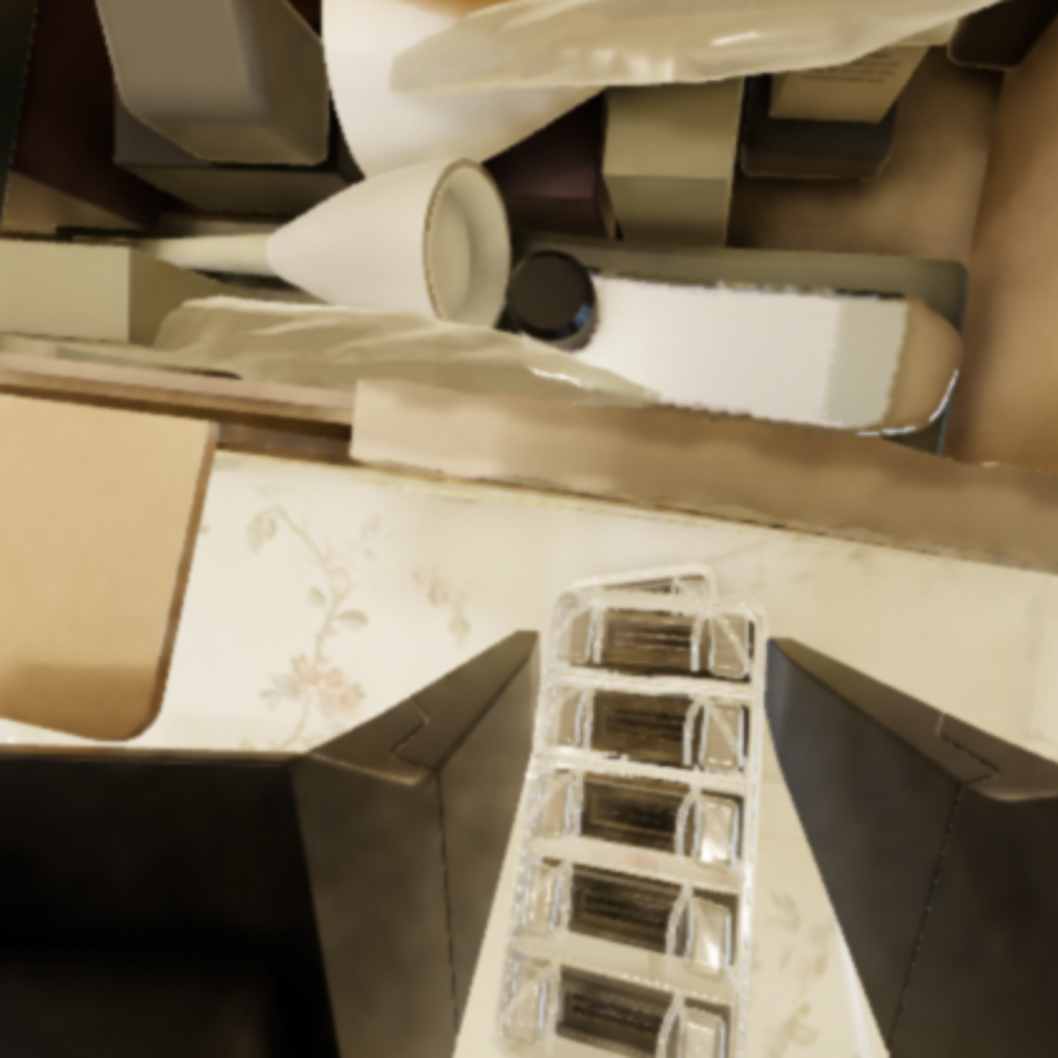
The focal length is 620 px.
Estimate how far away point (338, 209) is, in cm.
11.7
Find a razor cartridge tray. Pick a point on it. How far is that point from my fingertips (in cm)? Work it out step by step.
Where the fingertips would meet: pixel (647, 665), depth ≈ 11.1 cm
Razor cartridge tray: pixel (616, 966), depth ≈ 9.5 cm
Ahead = object depth − fingertip depth = 9.5 − 11.1 = -1.6 cm
Right of the fingertips ≈ -0.6 cm
Down from the fingertips ≈ 4.4 cm
Total distance = √(ahead² + right² + down²) = √((-1.6)² + (-0.6)² + 4.4²) = 4.7 cm
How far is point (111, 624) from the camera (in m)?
0.069
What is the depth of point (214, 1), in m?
0.095
